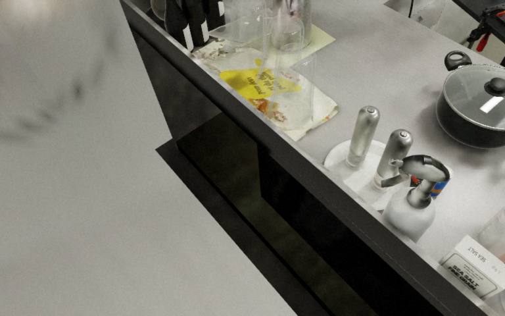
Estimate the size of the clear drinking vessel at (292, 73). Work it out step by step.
Physical size ≈ 24.8 cm
Opposite edges: (288, 129), (295, 42)
Size in pixels = √((295 − 288)² + (129 − 42)²) = 87 px
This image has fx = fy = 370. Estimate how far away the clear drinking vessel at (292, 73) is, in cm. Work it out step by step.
Depth = focal length × physical size / size in pixels = 370 × 24.8 / 87 = 105.5 cm
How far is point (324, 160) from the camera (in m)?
1.04
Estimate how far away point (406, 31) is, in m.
1.34
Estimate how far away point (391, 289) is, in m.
1.31
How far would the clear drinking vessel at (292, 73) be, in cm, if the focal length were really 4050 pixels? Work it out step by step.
Depth = focal length × physical size / size in pixels = 4050 × 24.8 / 87 = 1154.5 cm
